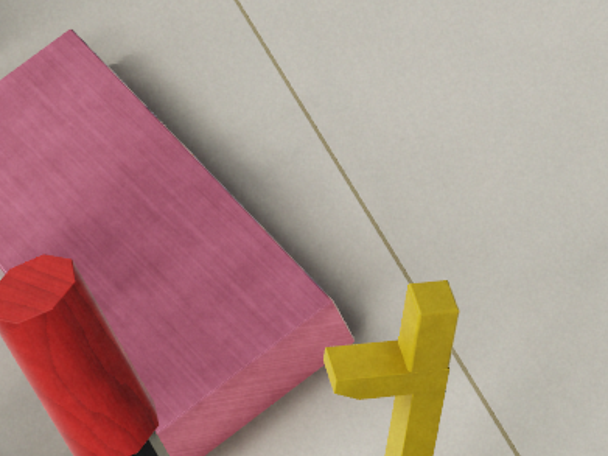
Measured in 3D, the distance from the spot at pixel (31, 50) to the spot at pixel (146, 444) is 0.459 meters.
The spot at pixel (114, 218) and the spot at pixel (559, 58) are 0.149 meters apart.
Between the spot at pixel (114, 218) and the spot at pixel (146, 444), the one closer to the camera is the spot at pixel (146, 444).
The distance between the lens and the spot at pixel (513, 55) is 0.947 meters.
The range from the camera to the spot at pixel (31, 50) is 1.027 meters.
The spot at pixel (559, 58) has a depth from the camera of 0.939 meters.
